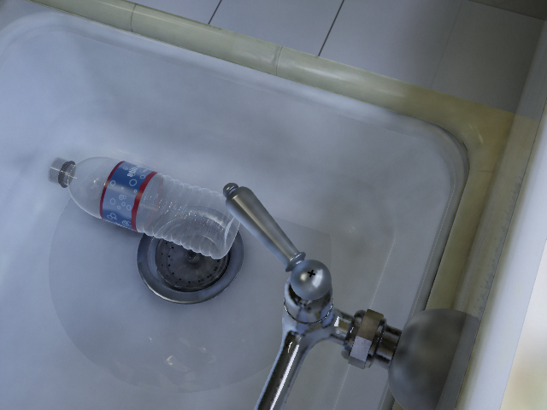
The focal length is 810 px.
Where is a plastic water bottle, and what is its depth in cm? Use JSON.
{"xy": [107, 196], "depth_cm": 81.9}
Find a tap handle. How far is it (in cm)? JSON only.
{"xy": [242, 199], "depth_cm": 46.1}
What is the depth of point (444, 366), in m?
0.455
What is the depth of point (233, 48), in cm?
75.6
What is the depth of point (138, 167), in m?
0.837
